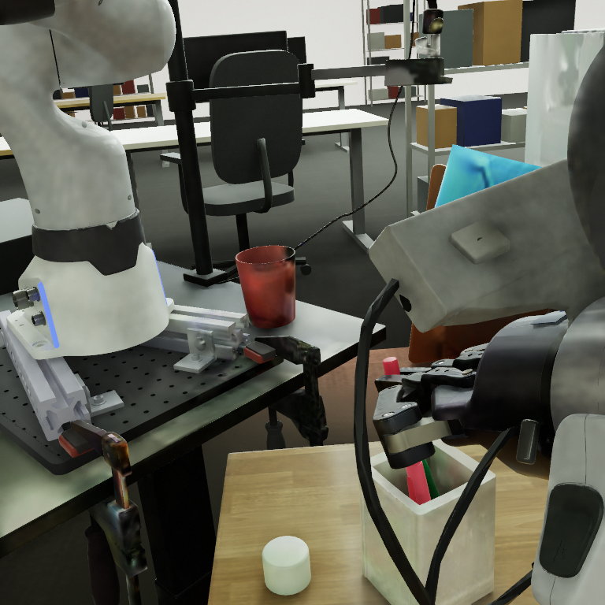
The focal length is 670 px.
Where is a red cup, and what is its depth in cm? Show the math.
Pixel: (271, 279)
Opposite edges: (265, 245), (265, 328)
Span in the image = 328 − 245 = 83 px
True span ≈ 12.1 cm
Distance from the camera = focal length × true span / span in the image = 670 × 12.1 / 83 = 97.7 cm
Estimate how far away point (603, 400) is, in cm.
22.9
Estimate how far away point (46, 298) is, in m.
0.731
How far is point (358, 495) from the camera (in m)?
0.586
